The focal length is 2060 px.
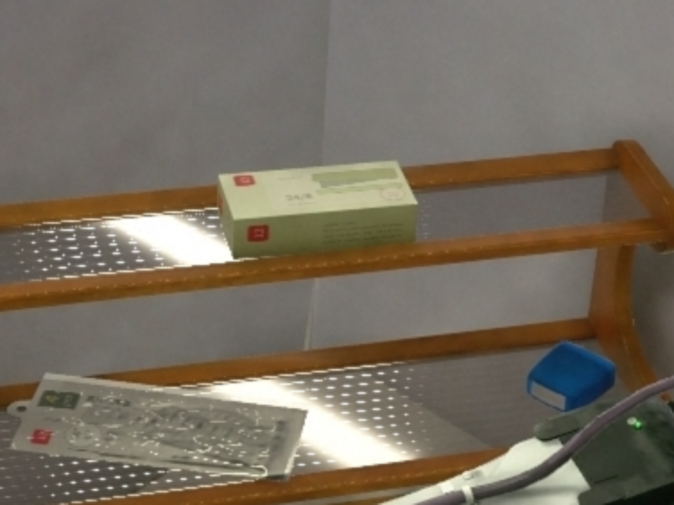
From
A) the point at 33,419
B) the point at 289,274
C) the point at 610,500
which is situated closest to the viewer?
the point at 610,500

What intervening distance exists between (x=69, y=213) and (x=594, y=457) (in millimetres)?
449

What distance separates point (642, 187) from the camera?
130.0cm

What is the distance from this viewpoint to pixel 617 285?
53.75 inches

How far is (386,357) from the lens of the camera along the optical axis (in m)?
1.376

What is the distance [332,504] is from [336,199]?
302mm

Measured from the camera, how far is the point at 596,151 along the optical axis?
53.02 inches

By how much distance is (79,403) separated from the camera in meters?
1.314

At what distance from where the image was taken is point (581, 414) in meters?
0.953

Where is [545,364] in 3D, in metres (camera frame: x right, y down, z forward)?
(0.137, 0.073, 1.346)

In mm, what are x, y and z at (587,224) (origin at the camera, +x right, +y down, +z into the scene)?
(155, -17, 1274)

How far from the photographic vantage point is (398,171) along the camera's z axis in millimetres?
1268

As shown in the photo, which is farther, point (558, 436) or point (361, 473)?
point (361, 473)

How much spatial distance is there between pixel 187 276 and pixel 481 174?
8.76 inches

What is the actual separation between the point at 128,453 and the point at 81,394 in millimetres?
67

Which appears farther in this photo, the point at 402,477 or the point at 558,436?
the point at 402,477

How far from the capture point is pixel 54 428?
129.2 cm
